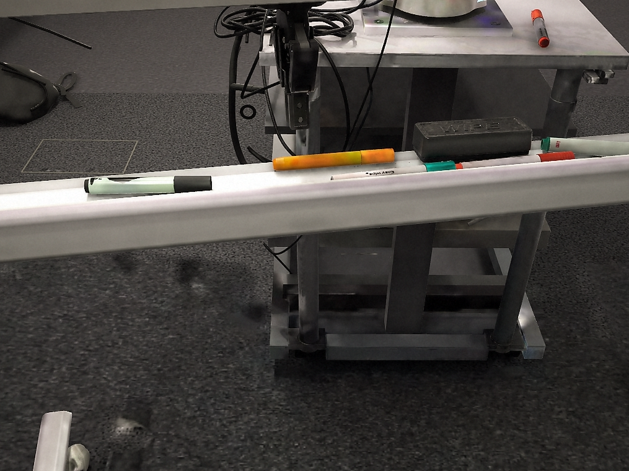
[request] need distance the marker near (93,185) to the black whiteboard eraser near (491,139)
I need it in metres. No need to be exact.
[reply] approximately 0.4 meters
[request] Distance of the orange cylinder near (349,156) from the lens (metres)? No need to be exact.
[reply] approximately 0.8 meters
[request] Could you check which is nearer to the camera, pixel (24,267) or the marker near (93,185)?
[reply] the marker near (93,185)
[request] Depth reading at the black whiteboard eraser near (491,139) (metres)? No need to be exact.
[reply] approximately 0.8 meters
